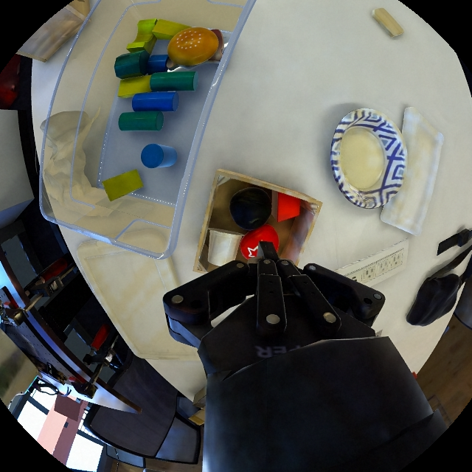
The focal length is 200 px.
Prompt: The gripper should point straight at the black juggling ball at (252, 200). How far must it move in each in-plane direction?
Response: left by 0.005 metres, then up by 0.030 metres

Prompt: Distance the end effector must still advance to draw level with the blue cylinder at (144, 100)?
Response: approximately 0.092 metres

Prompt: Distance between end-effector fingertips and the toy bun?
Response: approximately 0.275 metres

